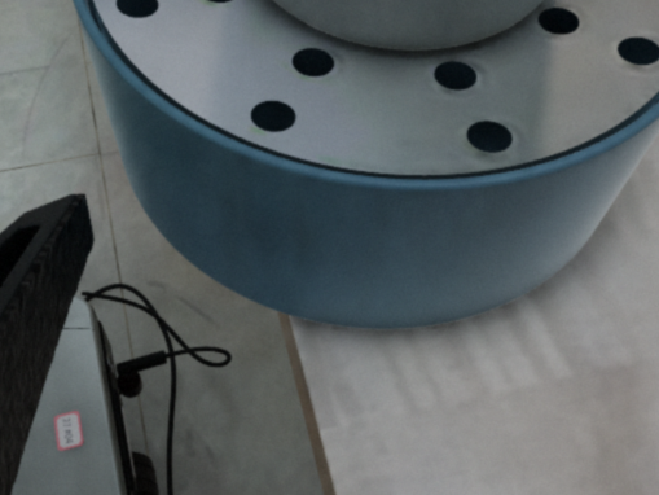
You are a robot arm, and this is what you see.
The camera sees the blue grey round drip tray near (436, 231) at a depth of 12.8 cm.
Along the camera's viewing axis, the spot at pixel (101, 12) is 13.4 cm out.
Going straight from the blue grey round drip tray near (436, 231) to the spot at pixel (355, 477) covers 4.9 cm.
